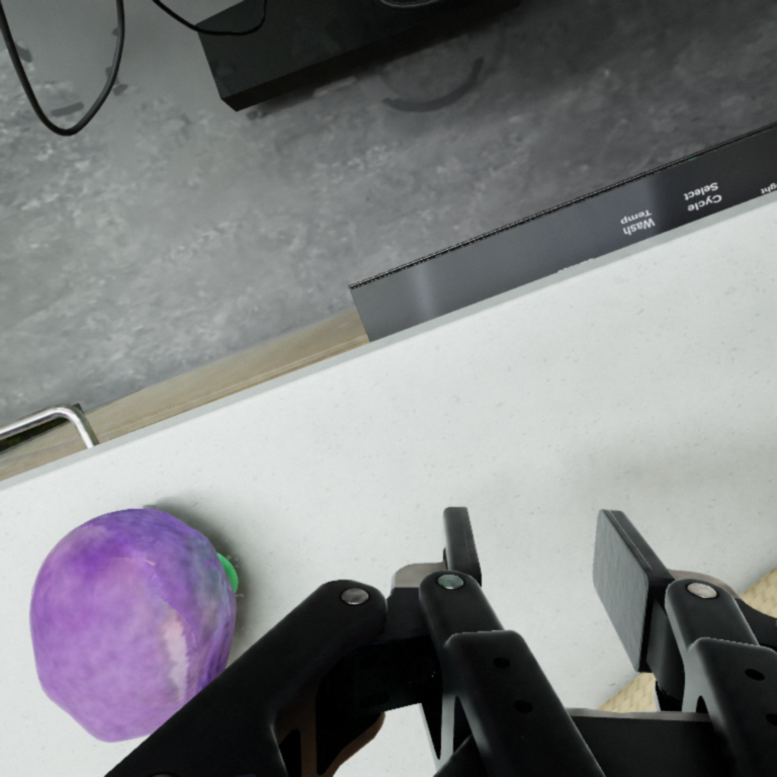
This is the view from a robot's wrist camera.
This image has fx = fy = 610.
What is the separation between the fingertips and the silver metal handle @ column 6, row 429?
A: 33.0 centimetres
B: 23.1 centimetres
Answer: A
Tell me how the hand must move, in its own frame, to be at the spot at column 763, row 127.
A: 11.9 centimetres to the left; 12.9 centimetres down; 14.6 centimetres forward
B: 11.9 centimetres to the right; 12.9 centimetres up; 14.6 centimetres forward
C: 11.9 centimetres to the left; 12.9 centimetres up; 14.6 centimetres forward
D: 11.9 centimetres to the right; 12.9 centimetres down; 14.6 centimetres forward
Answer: B
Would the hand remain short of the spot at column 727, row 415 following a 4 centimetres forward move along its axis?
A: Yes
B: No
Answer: A
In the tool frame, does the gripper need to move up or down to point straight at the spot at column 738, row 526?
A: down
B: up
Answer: A
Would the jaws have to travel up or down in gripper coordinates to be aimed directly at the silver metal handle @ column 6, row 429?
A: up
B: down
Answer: B
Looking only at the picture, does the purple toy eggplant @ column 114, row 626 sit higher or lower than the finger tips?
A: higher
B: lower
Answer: B
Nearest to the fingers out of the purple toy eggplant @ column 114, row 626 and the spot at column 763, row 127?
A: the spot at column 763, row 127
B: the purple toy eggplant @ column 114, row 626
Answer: B
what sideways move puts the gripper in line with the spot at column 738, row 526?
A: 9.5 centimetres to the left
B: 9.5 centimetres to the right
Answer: B
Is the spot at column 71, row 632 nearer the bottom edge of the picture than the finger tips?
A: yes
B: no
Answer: A
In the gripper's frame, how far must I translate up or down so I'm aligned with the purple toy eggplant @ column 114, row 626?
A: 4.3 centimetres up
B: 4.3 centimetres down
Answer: B
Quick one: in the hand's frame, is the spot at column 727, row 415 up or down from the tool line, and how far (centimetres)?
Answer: 1.5 centimetres up.
